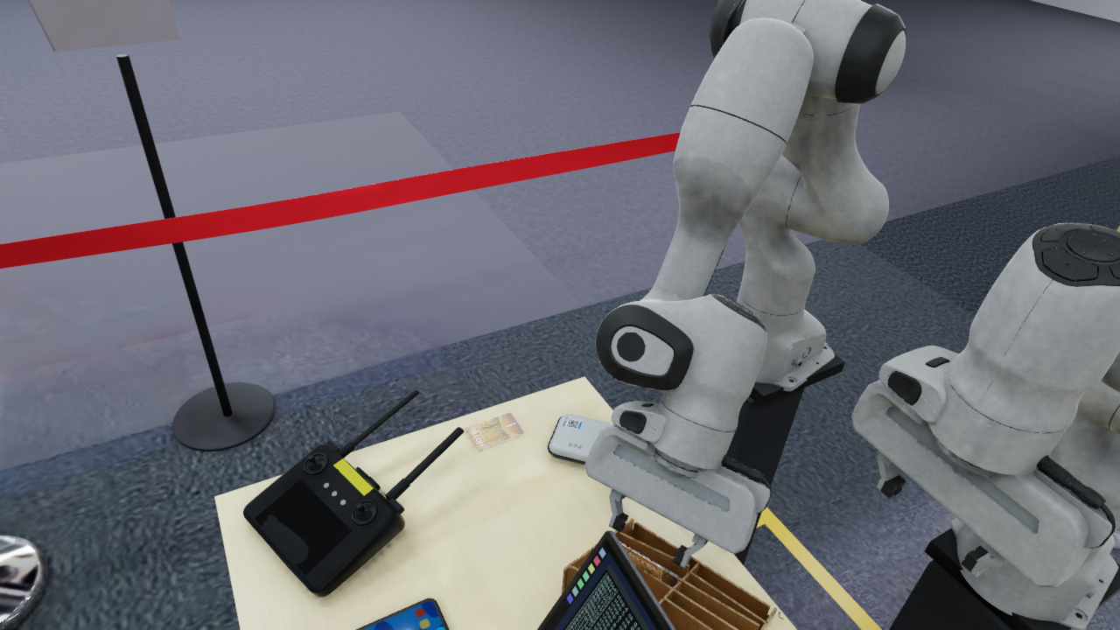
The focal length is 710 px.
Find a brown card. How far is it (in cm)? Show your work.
Position in the image: (488, 430)
Edge pixels: (469, 439), (517, 422)
Span in pixels = √((517 − 469)² + (439 − 422)²) = 51 px
True span ≈ 8.5 cm
Distance from the camera = focal length × true span / span in pixels = 710 × 8.5 / 51 = 118.3 cm
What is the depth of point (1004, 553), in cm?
56.2
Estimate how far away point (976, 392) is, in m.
0.52
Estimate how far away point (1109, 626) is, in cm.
172.5
